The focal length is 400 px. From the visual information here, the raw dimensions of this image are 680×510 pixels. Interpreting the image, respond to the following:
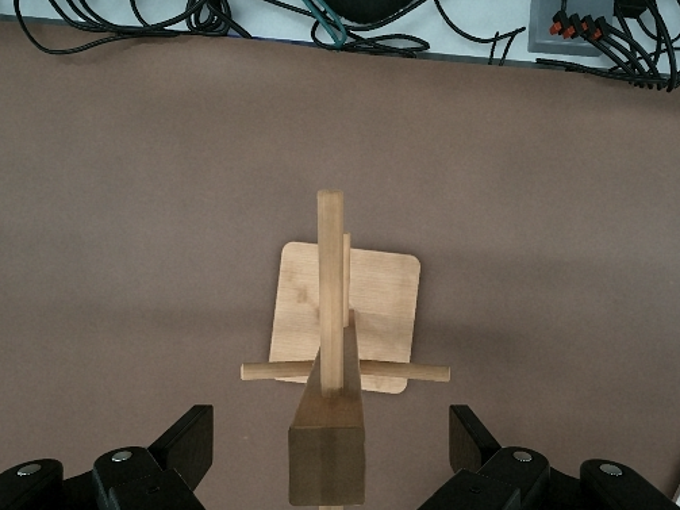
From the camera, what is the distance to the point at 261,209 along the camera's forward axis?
47.6cm

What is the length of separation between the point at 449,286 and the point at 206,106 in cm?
36.1

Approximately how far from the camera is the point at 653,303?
1.523ft

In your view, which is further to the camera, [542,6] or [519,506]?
[542,6]

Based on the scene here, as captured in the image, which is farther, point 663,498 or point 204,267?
point 204,267

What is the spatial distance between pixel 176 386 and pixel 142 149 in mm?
284

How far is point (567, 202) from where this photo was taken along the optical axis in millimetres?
468

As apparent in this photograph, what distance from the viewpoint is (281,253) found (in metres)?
0.46

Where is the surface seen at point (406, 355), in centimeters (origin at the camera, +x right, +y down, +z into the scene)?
(7.7, 11.6, 45.8)

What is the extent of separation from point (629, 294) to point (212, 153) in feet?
1.72

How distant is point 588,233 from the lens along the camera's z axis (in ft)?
1.53

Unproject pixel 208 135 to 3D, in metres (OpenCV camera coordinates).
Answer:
(-0.156, -0.142, 0.478)

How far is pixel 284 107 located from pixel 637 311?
48.6 cm

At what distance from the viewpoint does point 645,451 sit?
463mm

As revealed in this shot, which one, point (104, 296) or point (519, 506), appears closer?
point (519, 506)

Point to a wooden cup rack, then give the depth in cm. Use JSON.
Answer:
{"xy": [364, 317], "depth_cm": 45.9}

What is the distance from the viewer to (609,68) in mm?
473

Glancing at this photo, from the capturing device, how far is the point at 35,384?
18.94 inches
